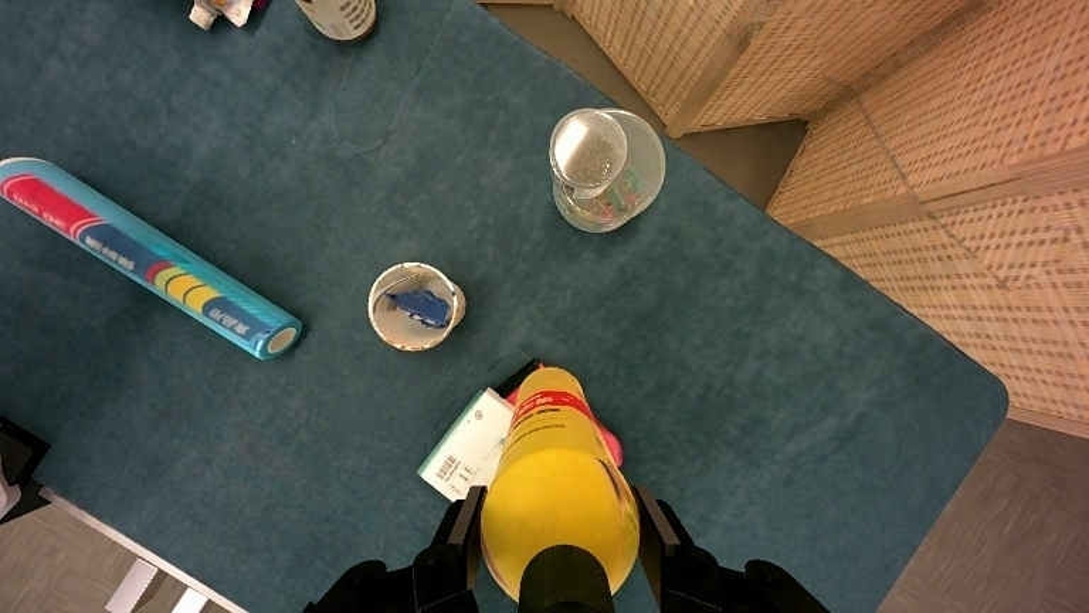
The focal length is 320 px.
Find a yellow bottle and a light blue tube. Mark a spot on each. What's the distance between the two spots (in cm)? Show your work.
Yellow bottle: pixel (542, 488), depth ≈ 11.5 cm
Light blue tube: pixel (230, 311), depth ≈ 31.0 cm
Gap in the image plane ≈ 30.7 cm
Depth gap = 31.0 − 11.5 = 19.5 cm
Straight-line distance = √(gap in the image plane² + depth gap²) = √(30.7² + 19.5²) = 36.4 cm
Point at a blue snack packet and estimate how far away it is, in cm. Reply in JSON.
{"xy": [426, 302], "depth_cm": 29.1}
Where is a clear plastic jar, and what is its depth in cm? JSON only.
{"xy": [570, 214], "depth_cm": 33.4}
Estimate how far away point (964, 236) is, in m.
0.595
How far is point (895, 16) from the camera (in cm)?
70.0
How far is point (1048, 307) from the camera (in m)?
0.544
